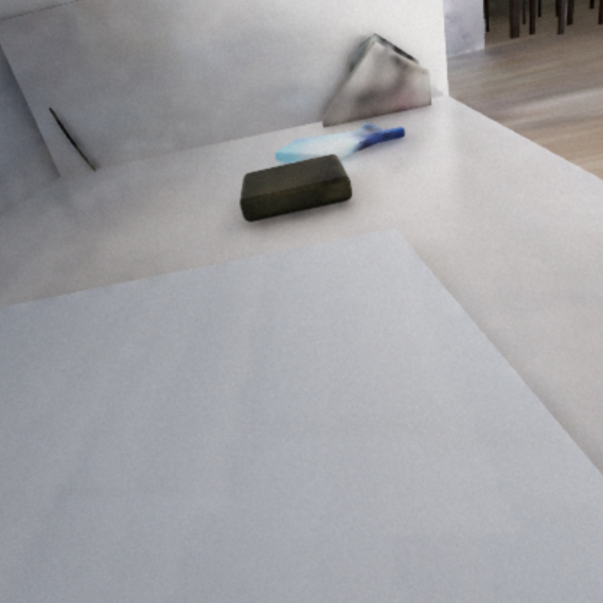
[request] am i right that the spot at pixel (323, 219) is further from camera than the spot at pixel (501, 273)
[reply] yes
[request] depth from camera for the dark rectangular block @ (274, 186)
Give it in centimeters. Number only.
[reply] 26.9
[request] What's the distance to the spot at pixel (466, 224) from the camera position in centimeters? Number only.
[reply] 21.7
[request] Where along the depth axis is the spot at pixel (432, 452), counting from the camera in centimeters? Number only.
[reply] 9.7
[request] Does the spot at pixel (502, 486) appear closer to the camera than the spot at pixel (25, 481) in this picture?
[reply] yes
